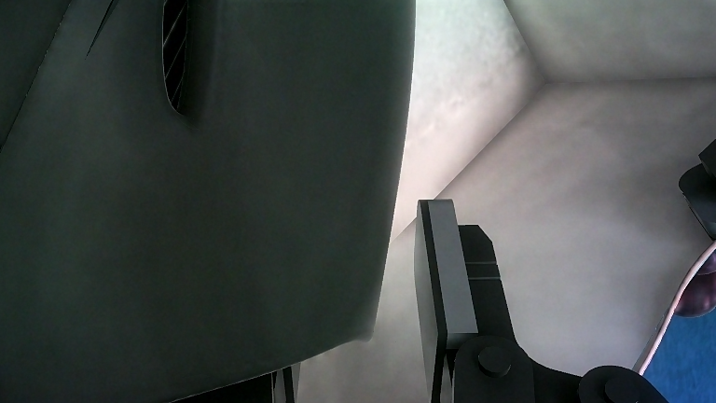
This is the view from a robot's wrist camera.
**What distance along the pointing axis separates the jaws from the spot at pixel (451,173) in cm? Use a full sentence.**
The approach-axis offset between the TCP and the spot at pixel (451,173) is 7.8 cm.

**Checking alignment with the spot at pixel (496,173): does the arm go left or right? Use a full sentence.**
Relative to my fingers, the spot at pixel (496,173) is on my right.

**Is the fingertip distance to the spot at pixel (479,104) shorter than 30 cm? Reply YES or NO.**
YES

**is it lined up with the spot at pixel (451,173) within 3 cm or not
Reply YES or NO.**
NO

